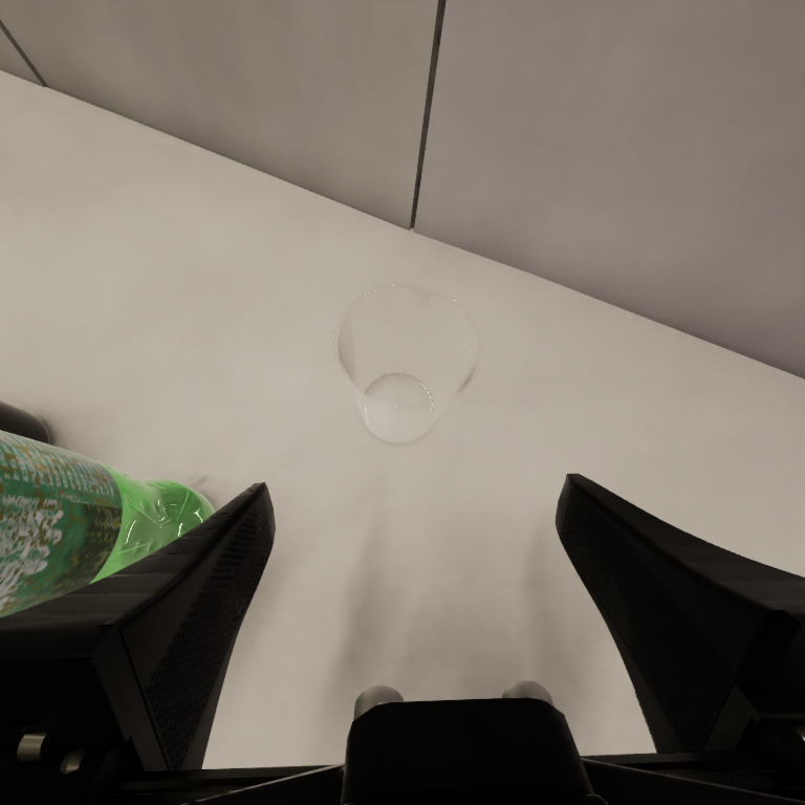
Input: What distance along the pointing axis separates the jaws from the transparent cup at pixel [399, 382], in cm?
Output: ~15.5 cm.
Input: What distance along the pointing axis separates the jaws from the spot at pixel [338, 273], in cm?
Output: ~22.1 cm.
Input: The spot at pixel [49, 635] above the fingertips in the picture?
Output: No.
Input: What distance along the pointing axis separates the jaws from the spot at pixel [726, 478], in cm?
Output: ~12.0 cm.
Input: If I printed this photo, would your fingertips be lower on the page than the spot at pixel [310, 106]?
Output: Yes.
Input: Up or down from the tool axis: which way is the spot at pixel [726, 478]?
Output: Down.
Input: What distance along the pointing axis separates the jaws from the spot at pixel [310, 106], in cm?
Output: ~22.0 cm.
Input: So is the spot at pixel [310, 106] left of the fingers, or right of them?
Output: Left.
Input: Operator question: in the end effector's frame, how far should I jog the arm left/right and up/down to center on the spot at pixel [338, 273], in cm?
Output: Left: 5.6 cm, then up: 7.4 cm.
